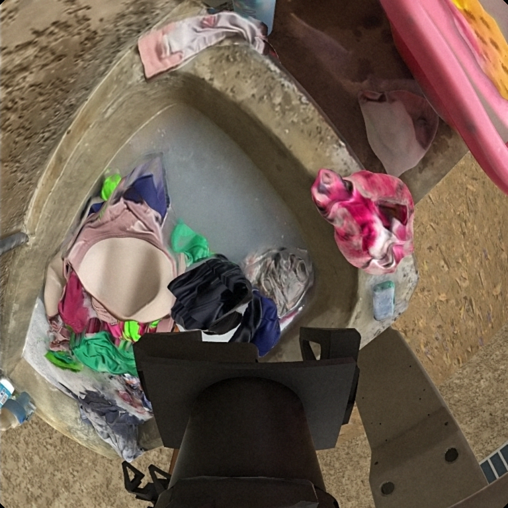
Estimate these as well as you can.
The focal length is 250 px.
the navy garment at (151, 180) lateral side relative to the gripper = Left.
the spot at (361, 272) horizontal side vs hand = Right.
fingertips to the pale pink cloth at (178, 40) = 33.2 centimetres.
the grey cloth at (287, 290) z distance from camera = 37.7 centimetres.
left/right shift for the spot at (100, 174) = Left 23.7 centimetres.
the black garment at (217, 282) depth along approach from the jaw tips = 13.2 centimetres.
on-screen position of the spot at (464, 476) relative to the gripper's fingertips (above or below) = Below.
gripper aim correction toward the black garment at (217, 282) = Left 4.7 centimetres, then up 1.8 centimetres.
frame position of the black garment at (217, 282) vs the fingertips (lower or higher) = Higher.
